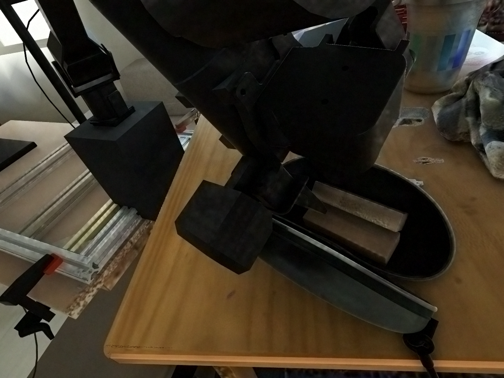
- true length of the rectangular block at pixel (364, 204) (centimeters): 7.6
